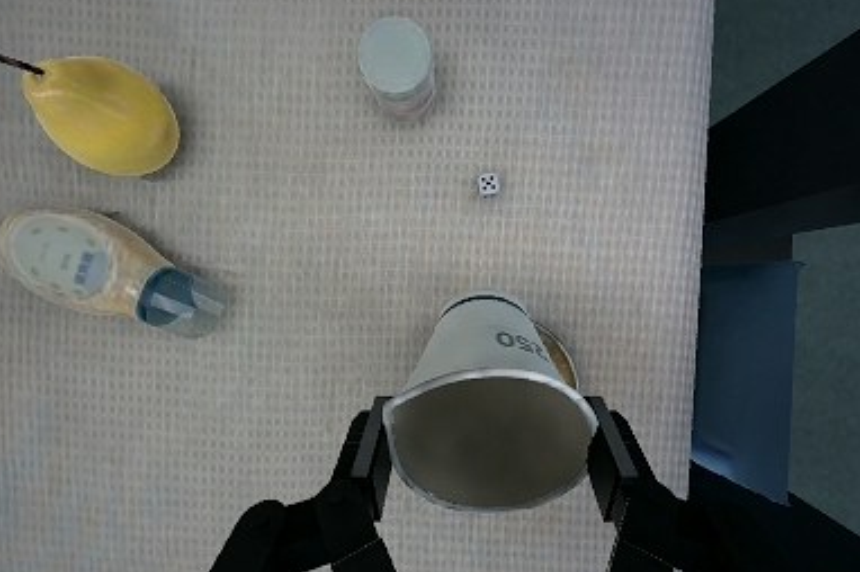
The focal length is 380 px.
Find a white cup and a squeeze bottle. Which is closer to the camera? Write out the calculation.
White cup: at (521, 442), depth ≈ 17.1 cm
Squeeze bottle: at (102, 278), depth ≈ 27.8 cm
Comparison: 17.1 < 27.8
Closer to the camera: white cup
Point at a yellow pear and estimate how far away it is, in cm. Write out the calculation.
Pixel: (142, 124)
Endpoints: (44, 128), (111, 60)
Apparent size = sqrt((111 - 44)^2 + (128 - 60)^2) = 95 px
True size ≈ 6.2 cm
Distance from the camera = focal length * true size / apparent size = 380 * 6.2 / 95 = 24.8 cm
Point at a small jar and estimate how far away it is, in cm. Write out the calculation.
Pixel: (422, 104)
Endpoints: (383, 109), (436, 93)
Apparent size = sqrt((436 - 383)^2 + (109 - 93)^2) = 55 px
True size ≈ 4.5 cm
Distance from the camera = focal length * true size / apparent size = 380 * 4.5 / 55 = 31.1 cm
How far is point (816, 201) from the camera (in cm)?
38.6
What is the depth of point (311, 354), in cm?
32.3
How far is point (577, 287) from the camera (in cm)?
32.0
